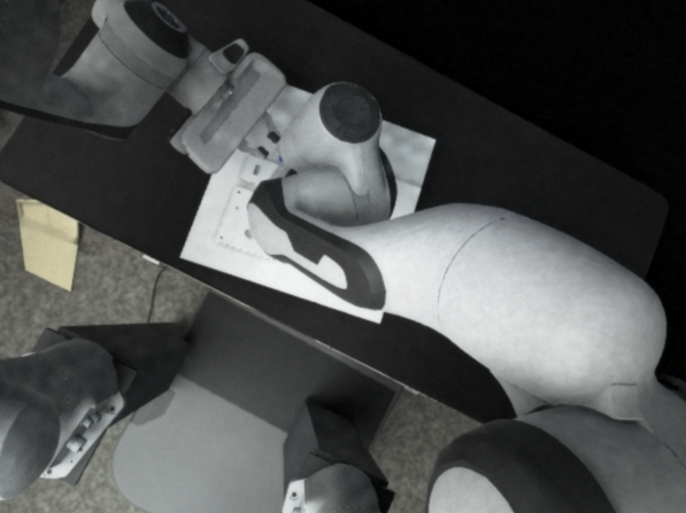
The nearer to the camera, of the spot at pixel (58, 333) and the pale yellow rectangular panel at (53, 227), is the spot at pixel (58, 333).
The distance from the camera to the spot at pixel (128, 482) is 1164 millimetres.
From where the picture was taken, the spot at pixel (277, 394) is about 1250 millimetres away.
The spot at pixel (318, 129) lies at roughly 468 millimetres from the camera.
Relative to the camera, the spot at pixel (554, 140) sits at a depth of 921 millimetres.
